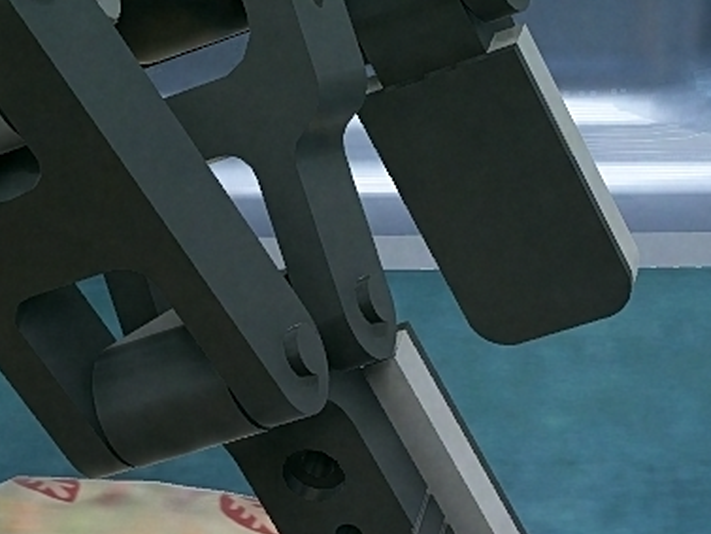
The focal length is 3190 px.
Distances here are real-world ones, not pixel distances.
The distance from point (413, 142) to point (195, 114) is 7.4 centimeters.
In camera coordinates, point (238, 219) has a depth of 29.5 centimeters.
Between point (640, 150) and point (195, 114), the one more in the foreground is point (195, 114).
Of point (408, 355) and point (491, 300), the lower depth value goes to point (408, 355).
Point (238, 219) and point (408, 355) sit about 3.4 centimeters from each other.
Of point (327, 465) and point (413, 142), the one farther from the camera is point (413, 142).
